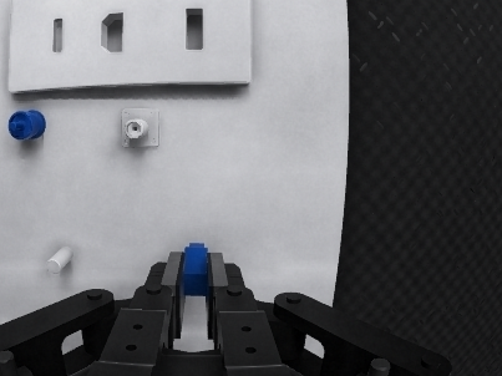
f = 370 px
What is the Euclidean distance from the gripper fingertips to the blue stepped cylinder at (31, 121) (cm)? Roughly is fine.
Approx. 10 cm.
